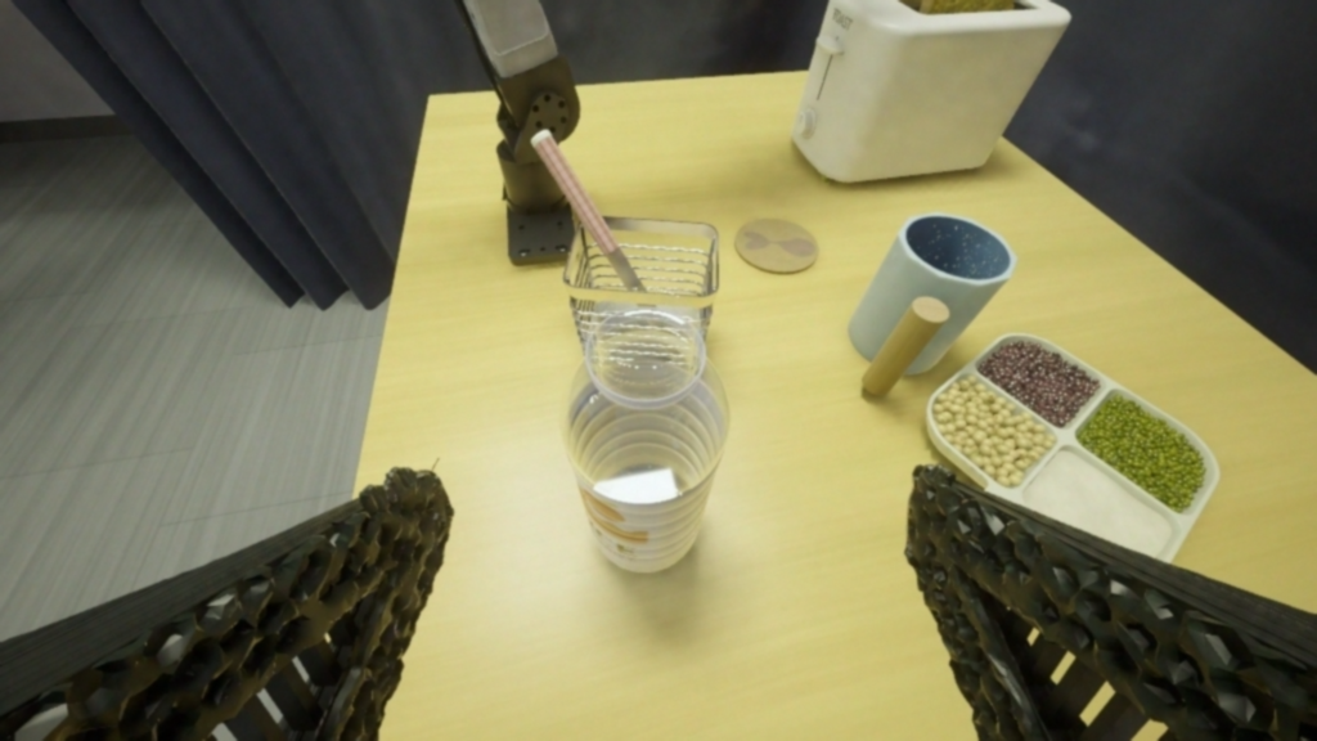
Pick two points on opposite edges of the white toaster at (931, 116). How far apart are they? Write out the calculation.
Physical span ≈ 17.4 cm
Opposite edges: (931, 15), (931, 172)
Span in the image = 172 - 15 = 157 px
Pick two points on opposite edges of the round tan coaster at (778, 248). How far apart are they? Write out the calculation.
Physical span ≈ 9.2 cm
Opposite edges: (734, 247), (819, 247)
Span in the image = 819 - 734 = 85 px
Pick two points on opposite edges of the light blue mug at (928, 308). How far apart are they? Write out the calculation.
Physical span ≈ 8.2 cm
Opposite edges: (879, 266), (960, 335)
Span in the image = √((960 - 879)² + (335 - 266)²) = 106 px
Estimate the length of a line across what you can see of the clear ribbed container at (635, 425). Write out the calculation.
Physical span ≈ 6.8 cm
Opposite edges: (560, 401), (722, 454)
Span in the image = √((722 - 560)² + (454 - 401)²) = 170 px
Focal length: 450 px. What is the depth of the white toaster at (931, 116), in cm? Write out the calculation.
Depth = focal length × physical span / span in the image = 450 × 17.4 / 157 = 49.9 cm
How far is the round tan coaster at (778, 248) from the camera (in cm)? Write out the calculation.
Depth = focal length × physical span / span in the image = 450 × 9.2 / 85 = 48.7 cm
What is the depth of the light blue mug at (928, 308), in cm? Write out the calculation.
Depth = focal length × physical span / span in the image = 450 × 8.2 / 106 = 34.8 cm
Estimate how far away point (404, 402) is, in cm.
36.0
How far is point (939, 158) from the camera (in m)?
0.549
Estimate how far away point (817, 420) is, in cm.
36.0
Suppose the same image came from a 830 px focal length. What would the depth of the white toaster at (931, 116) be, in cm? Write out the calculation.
Depth = focal length × physical span / span in the image = 830 × 17.4 / 157 = 92.0 cm
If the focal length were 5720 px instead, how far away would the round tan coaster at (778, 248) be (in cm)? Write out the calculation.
Depth = focal length × physical span / span in the image = 5720 × 9.2 / 85 = 619.1 cm
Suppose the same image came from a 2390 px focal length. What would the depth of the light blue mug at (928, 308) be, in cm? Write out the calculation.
Depth = focal length × physical span / span in the image = 2390 × 8.2 / 106 = 184.9 cm
